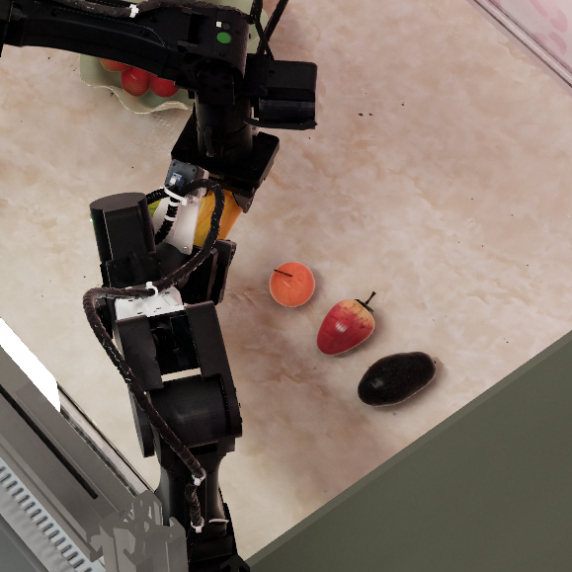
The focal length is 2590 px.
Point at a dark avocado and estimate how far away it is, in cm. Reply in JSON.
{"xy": [380, 383], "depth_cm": 276.7}
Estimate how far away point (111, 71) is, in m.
3.015
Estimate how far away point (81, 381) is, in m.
2.816
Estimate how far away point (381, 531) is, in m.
1.744
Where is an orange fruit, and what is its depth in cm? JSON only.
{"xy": [283, 286], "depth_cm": 284.7}
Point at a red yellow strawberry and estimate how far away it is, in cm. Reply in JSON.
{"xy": [331, 338], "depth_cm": 281.7}
